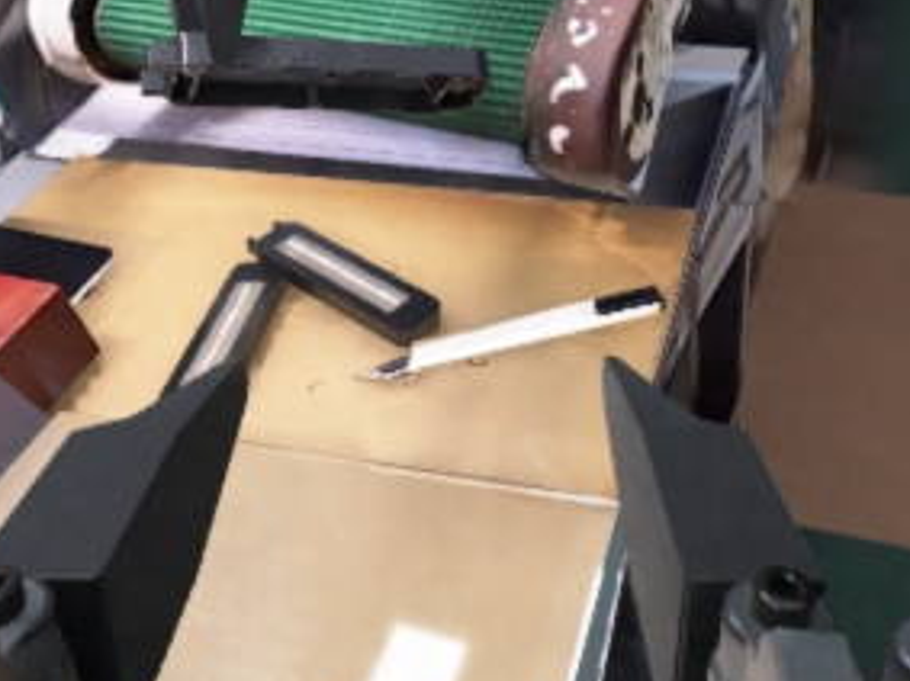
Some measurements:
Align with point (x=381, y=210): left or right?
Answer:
left
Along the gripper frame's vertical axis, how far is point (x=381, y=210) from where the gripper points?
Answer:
122 millimetres down
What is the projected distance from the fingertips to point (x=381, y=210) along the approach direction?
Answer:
423 millimetres
